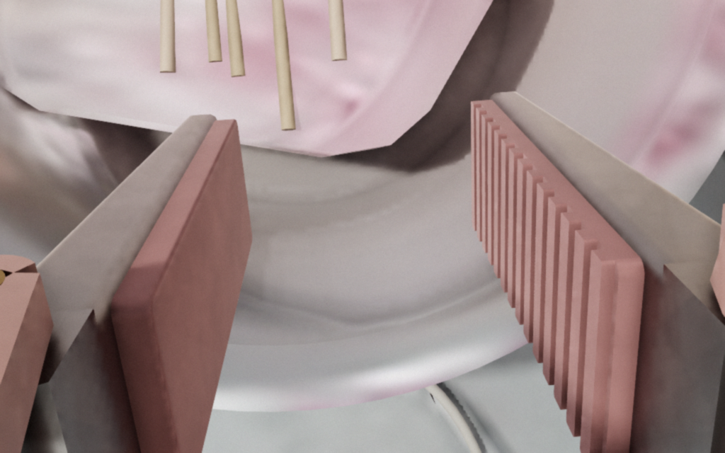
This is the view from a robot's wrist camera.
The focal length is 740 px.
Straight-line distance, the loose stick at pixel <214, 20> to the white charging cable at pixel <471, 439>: 0.180 m.
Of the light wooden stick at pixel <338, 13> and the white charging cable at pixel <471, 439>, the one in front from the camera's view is the light wooden stick.
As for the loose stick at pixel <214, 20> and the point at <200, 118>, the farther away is the loose stick at pixel <214, 20>.
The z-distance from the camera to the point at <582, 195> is 0.069 m.
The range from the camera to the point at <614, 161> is 0.074 m.
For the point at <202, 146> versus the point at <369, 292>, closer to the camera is the point at <202, 146>.
